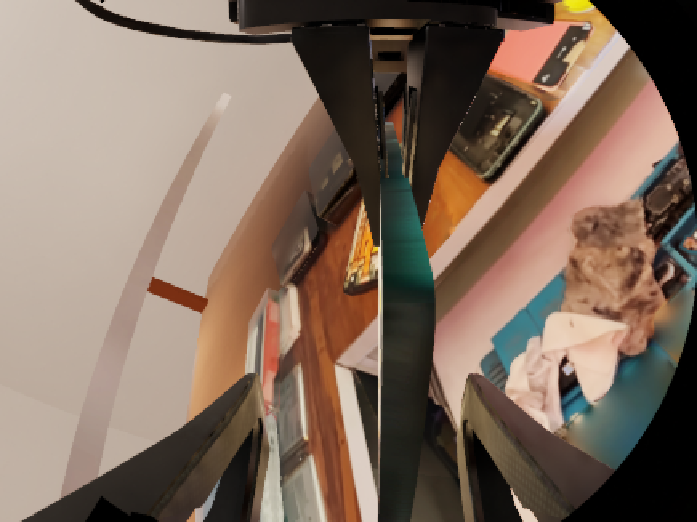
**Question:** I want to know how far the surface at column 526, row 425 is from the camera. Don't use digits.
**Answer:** seven centimetres

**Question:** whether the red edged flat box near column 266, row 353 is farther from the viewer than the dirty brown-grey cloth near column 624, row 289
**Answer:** yes

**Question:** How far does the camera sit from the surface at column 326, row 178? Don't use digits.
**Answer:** fifty-two centimetres

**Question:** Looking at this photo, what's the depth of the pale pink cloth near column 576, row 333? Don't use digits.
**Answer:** twenty-seven centimetres

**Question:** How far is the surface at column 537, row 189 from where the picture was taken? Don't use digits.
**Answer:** thirty-eight centimetres

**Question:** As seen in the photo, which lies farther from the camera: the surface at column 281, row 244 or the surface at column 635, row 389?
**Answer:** the surface at column 281, row 244

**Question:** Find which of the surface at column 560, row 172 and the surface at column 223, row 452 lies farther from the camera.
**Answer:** the surface at column 560, row 172

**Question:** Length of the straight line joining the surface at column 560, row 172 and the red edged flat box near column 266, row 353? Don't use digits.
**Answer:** thirty-seven centimetres

